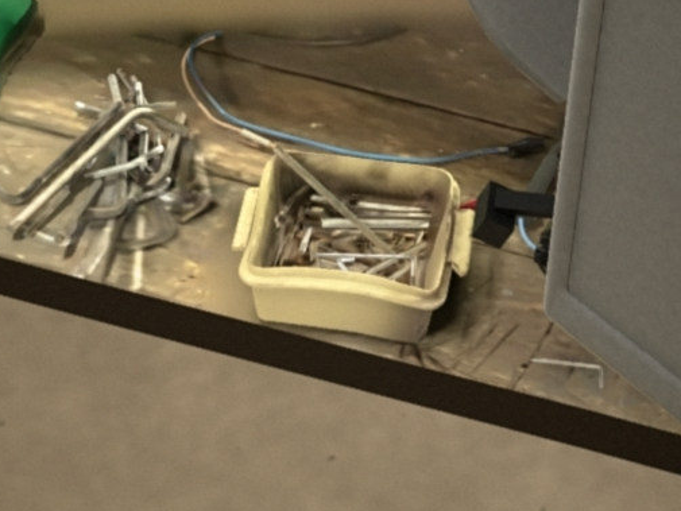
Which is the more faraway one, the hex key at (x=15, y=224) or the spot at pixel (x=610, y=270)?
the hex key at (x=15, y=224)
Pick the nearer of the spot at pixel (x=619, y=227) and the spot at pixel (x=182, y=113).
the spot at pixel (x=619, y=227)
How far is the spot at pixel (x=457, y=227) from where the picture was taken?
roughly 2.21m
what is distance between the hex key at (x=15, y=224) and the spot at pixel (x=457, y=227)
roughly 0.35m
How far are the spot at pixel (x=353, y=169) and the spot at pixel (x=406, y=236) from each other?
roughly 0.07m
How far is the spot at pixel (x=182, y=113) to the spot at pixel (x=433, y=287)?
roughly 0.30m
